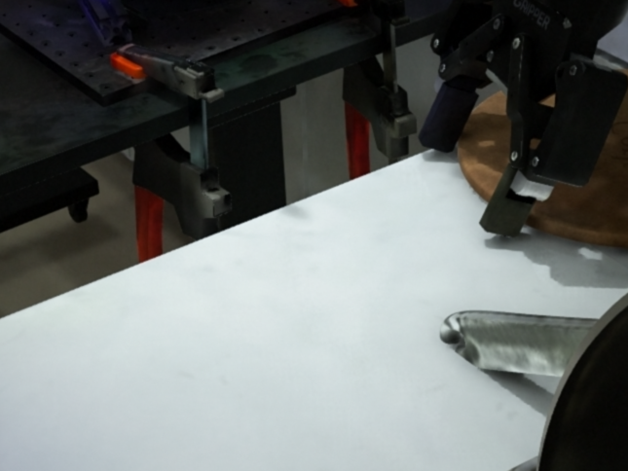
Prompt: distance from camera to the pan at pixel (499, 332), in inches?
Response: 27 inches.

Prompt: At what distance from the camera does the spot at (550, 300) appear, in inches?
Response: 29 inches.

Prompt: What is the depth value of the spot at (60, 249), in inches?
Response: 99 inches.

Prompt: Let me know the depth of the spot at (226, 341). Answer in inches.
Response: 29 inches.

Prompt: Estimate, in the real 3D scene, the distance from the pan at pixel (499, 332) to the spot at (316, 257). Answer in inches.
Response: 5 inches.

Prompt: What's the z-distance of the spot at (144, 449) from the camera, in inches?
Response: 26 inches.

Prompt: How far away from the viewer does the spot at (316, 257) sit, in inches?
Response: 31 inches.

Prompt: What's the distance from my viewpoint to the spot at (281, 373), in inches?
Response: 28 inches.

